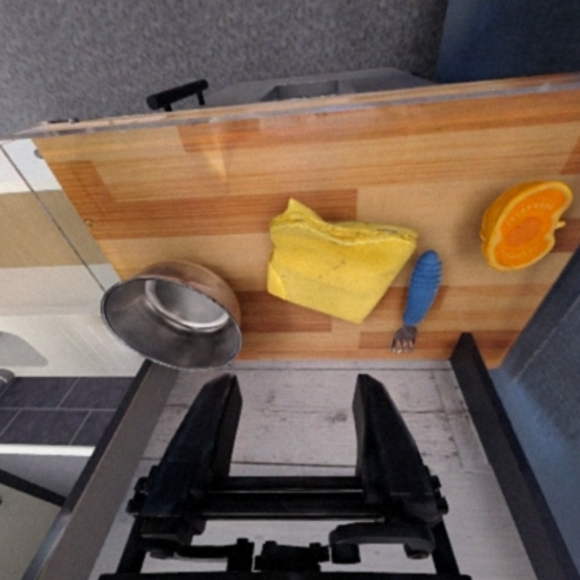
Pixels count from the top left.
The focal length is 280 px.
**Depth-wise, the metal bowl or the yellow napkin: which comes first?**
yellow napkin

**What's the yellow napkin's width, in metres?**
0.106

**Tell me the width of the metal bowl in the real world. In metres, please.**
0.118

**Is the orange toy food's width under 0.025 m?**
no

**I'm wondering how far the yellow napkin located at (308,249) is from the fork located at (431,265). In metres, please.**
0.100

